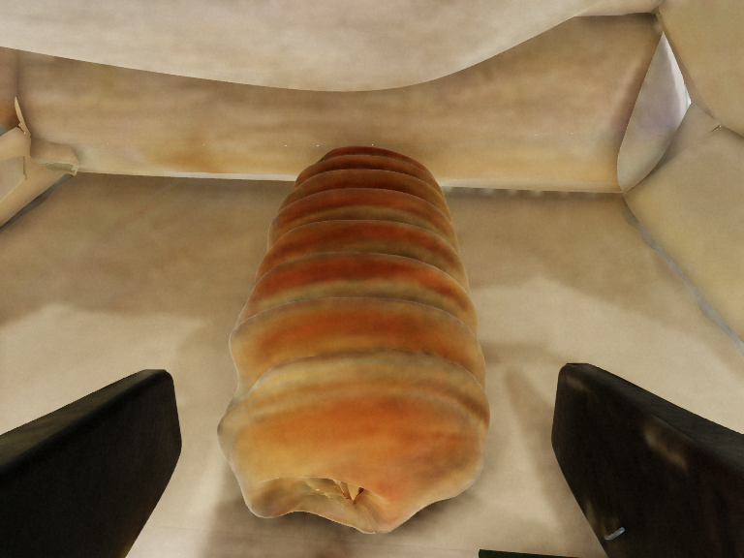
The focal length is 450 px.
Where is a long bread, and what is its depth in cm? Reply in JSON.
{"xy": [367, 450], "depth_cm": 8.3}
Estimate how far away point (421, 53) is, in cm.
10.0
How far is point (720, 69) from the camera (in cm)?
16.1
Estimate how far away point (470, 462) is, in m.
0.09
